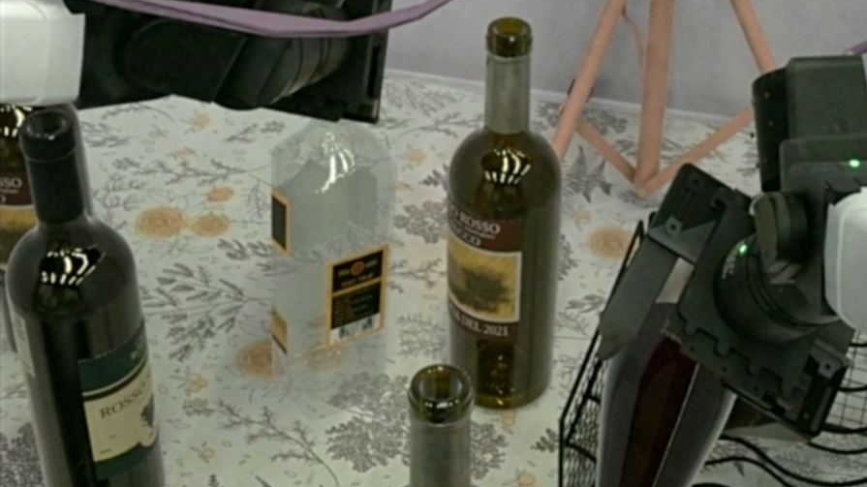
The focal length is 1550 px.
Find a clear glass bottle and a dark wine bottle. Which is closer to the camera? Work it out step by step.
Clear glass bottle: at (342, 349), depth: about 101.0 cm
Dark wine bottle: at (89, 361), depth: about 89.8 cm
Depths: 89.8 < 101.0
Closer to the camera: dark wine bottle
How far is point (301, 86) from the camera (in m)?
0.800
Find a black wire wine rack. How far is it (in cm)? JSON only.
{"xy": [564, 444], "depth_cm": 87.4}
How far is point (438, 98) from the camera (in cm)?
138.9
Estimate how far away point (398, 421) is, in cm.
106.1
